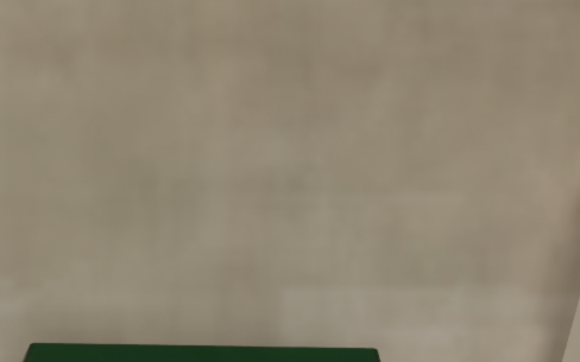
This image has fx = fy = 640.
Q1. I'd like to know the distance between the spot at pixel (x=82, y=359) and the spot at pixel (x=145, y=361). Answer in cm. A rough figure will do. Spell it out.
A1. one centimetre

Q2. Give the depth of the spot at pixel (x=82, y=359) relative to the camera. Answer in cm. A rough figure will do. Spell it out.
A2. nine centimetres

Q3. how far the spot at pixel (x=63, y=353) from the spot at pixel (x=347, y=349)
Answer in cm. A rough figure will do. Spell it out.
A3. four centimetres

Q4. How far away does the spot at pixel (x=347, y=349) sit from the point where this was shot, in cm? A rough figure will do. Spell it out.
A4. ten centimetres

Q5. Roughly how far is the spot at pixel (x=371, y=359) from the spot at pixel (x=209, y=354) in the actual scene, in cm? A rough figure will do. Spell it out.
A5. two centimetres

